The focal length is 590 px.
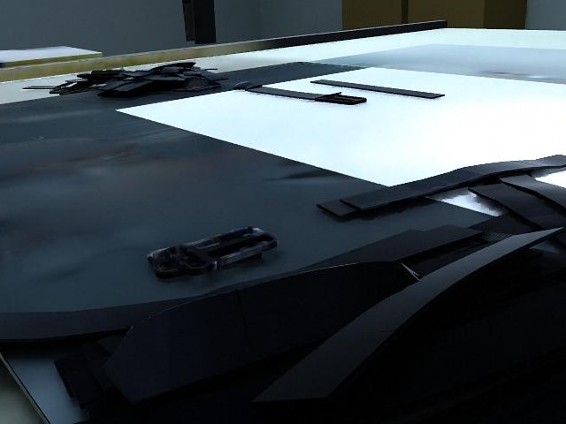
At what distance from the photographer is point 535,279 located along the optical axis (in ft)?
0.506

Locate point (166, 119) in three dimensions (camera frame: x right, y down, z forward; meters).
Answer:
(-0.085, -0.068, 0.436)

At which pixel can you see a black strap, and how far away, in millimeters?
(216,340), 120 millimeters

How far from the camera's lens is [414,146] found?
1.090 ft

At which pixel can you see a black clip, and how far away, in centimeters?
(200, 255), 19.4 centimeters

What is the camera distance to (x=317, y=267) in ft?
0.578

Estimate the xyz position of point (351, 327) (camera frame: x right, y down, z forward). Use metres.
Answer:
(0.015, 0.024, 0.126)

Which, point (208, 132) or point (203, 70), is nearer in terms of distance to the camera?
point (208, 132)

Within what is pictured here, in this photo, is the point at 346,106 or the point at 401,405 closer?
the point at 401,405

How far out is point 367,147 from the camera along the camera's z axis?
33.5 centimetres

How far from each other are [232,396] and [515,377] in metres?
0.054

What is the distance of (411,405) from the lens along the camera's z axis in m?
0.105

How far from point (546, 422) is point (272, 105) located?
0.393 meters

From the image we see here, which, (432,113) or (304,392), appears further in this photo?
(432,113)

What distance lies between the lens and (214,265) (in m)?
0.188

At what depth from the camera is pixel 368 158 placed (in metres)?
0.313

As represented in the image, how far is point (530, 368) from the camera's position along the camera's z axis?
0.380 feet

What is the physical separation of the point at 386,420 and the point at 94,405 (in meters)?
0.062

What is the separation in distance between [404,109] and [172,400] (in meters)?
0.352
